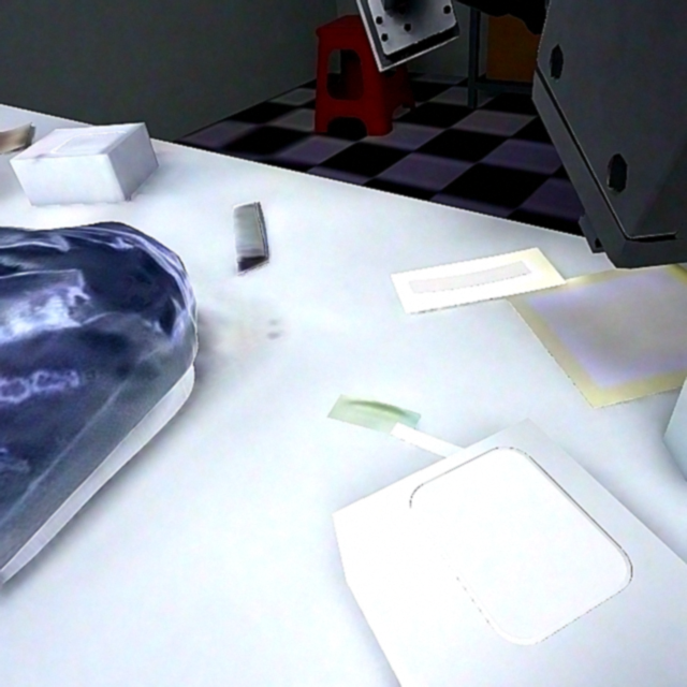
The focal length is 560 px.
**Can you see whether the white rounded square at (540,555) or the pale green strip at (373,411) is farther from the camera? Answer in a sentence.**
Between the white rounded square at (540,555) and the pale green strip at (373,411), the one lying at greater depth is the pale green strip.

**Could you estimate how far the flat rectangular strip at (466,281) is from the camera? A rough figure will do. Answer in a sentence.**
The camera is separated from the flat rectangular strip at (466,281) by 0.34 meters.

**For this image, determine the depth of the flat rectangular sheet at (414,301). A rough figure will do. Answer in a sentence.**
From the lens, the flat rectangular sheet at (414,301) is about 0.33 meters away.

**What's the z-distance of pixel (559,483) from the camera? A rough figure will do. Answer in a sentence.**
The range from the camera to pixel (559,483) is 0.18 meters.

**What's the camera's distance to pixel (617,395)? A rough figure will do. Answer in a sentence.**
Measured from the camera, pixel (617,395) is 0.26 meters away.

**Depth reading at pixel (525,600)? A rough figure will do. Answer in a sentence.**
Pixel (525,600) appears at a camera distance of 0.15 meters.

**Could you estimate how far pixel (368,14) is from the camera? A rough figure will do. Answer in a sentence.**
The distance between the lens and pixel (368,14) is 0.29 meters.

